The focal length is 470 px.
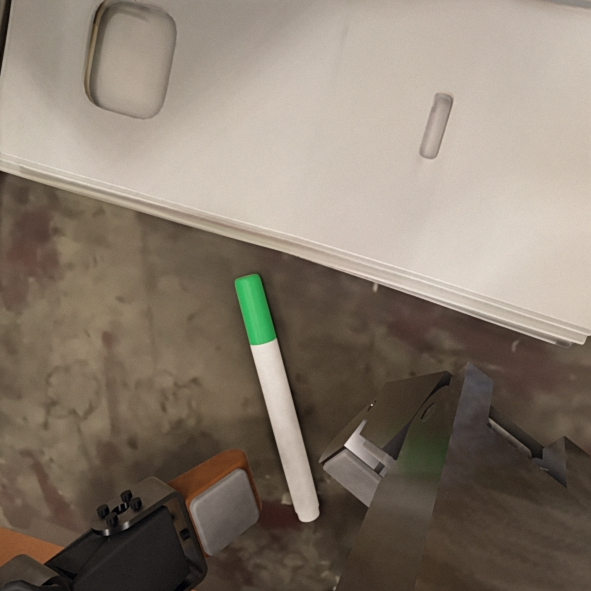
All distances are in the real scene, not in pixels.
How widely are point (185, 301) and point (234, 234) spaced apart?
51mm

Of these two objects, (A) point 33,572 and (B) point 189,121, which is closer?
(A) point 33,572

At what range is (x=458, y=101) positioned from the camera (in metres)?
0.174

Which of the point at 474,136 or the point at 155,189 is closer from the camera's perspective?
the point at 474,136

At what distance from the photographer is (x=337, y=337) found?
227 mm

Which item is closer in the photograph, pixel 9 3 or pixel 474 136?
pixel 474 136

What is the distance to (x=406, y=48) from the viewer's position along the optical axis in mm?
173

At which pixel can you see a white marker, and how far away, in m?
(280, 398), 0.221 m

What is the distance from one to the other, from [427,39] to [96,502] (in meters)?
0.271

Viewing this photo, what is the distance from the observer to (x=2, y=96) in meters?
0.202

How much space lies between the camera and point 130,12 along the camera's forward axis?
0.190 meters

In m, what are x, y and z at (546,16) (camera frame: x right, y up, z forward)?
(0.090, 0.100, 0.168)

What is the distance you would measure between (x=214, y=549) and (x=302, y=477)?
0.068 m

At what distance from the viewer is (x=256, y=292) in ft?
0.705

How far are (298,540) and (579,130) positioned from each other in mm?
228

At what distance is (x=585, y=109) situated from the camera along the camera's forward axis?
0.170 m

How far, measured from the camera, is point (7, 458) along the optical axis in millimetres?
252

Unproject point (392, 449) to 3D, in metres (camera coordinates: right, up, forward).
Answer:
(0.023, -0.037, 0.113)
